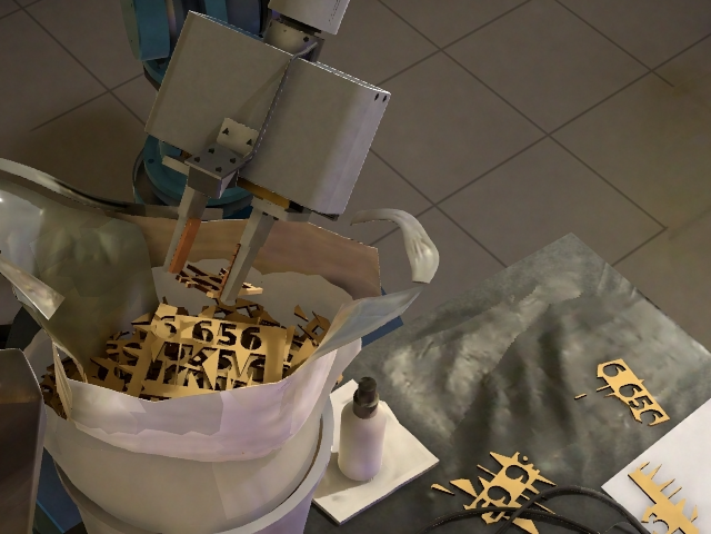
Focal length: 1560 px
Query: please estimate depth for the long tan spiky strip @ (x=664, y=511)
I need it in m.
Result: 1.269 m
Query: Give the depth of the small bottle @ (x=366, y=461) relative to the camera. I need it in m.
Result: 1.244 m
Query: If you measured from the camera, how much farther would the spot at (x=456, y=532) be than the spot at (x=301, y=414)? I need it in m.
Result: 0.211 m
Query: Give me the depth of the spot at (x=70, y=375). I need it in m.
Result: 1.084 m
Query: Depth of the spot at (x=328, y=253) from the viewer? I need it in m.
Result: 1.090 m
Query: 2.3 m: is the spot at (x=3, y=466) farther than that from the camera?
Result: No
